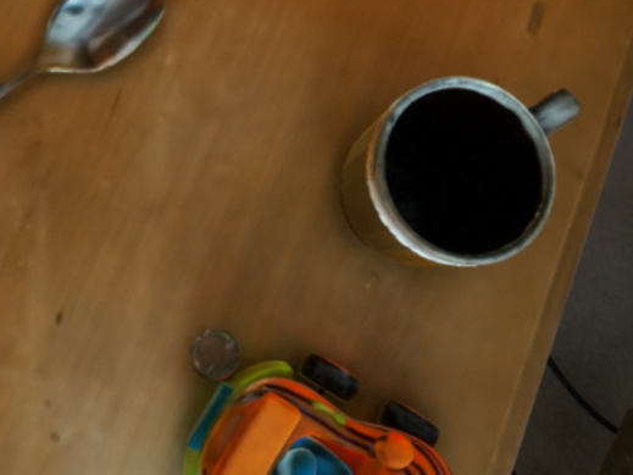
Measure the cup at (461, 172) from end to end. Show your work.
Physical span ≈ 8.4 cm
Opposite edges: (346, 160), (555, 183)
Span in the image = √((555 - 346)² + (183 - 160)²) = 210 px
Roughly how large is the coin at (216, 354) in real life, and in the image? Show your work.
Physical span ≈ 2.4 cm
Opposite edges: (189, 354), (241, 354)
Span in the image = 241 - 189 = 52 px
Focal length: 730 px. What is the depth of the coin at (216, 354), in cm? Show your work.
Depth = focal length × physical span / span in the image = 730 × 2.4 / 52 = 33.7 cm
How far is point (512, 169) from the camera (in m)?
0.314
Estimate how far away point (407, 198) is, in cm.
36.1
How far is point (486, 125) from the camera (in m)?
0.316
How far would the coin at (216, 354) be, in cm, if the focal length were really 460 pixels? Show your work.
Depth = focal length × physical span / span in the image = 460 × 2.4 / 52 = 21.2 cm
